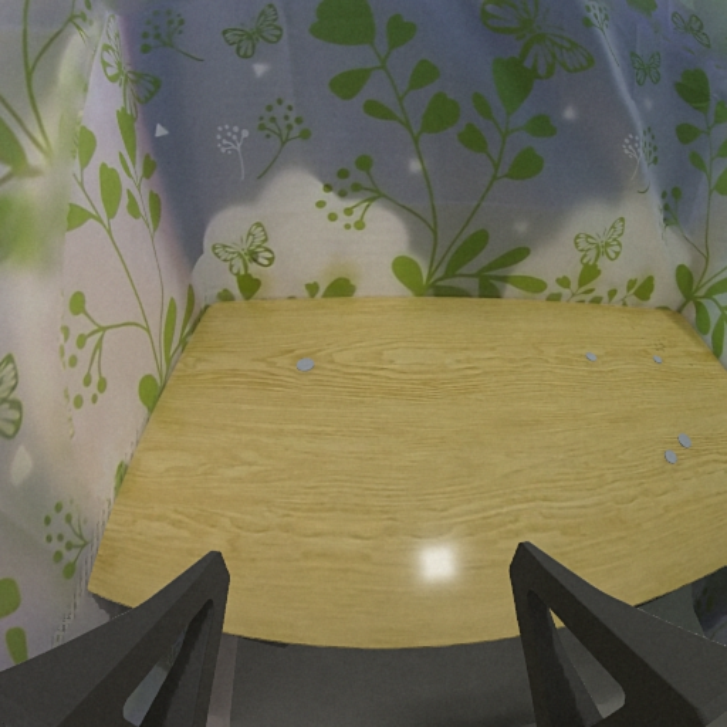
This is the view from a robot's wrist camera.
Input: To get the tool pointing straight at the point at (310, 639), which way do I go and by how much? Answer in a sentence.
Output: Adjust 0.049 meters left and 0.227 meters down.
Input: The point at (310, 639): still ahead of the fingertips after they advance 0.2 meters in the direction they face? Write 1 for yes and 0 for no.
Output: 0
Input: State the lateral offset of the point at (78, 423) with respect to the gripper tips. Tell me briefly.
Output: Best guess: 0.280 meters left.
